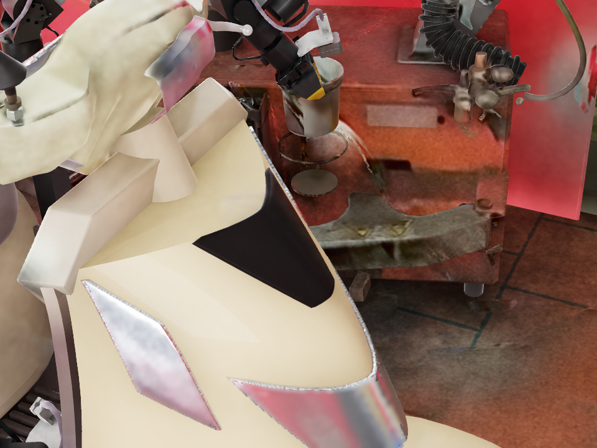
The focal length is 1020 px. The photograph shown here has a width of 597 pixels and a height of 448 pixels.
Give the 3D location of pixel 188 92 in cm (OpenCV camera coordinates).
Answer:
(-22.2, -26.6, 207.0)

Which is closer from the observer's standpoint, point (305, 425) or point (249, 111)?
point (305, 425)

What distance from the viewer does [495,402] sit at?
6.724 feet

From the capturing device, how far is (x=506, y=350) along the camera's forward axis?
7.126ft

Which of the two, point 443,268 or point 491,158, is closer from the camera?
point 491,158

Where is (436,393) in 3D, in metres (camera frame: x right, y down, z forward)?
(0.283, 0.346, 2.077)

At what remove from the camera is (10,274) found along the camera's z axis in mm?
1486

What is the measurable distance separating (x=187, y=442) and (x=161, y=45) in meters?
0.43

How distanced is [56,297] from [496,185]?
1.19 metres

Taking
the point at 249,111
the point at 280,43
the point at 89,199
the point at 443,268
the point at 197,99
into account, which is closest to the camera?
the point at 89,199

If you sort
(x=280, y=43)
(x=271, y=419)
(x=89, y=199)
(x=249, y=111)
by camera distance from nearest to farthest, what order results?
(x=89, y=199) → (x=271, y=419) → (x=280, y=43) → (x=249, y=111)

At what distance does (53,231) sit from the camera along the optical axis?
1027 millimetres

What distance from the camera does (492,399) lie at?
205.7cm

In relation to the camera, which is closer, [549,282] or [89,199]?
[89,199]

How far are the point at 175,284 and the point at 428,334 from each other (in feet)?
4.06

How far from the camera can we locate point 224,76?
2062mm

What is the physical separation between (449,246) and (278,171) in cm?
41.5

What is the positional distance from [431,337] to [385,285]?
0.675 feet

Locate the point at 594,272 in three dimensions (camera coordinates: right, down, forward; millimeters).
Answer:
(694, 114, 2375)

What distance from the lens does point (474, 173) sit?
82.20 inches

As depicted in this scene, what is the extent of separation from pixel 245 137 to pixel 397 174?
0.91 metres

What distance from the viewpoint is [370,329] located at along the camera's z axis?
2.25m

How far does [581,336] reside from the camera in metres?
2.20
